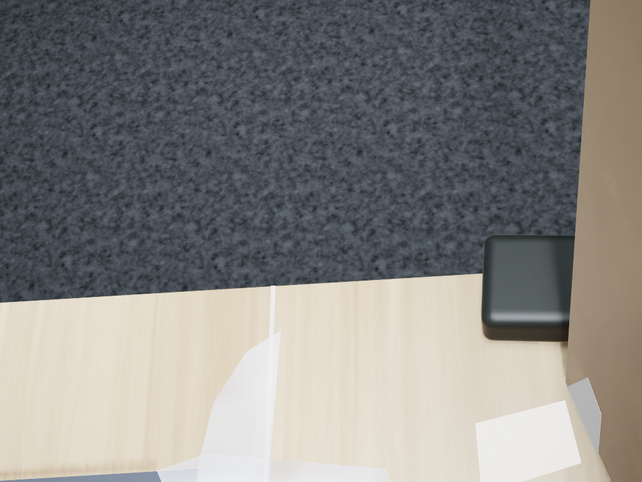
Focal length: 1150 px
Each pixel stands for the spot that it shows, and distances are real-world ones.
| point 259,181 distance from point 305,412 | 3.2 feet. |
| more distant of point 33,160 / point 305,412 | Point 33,160. |
| point 220,69 depth | 5.2 feet. |
| farther from lens, point 325,335 or point 259,181 | Point 259,181. |
| viewer distance to point 106,230 | 4.8 feet. |
| point 627,442 distance from viewpoint | 1.4 feet. |
| spatial distance point 627,442 to point 33,160 | 4.1 feet. |
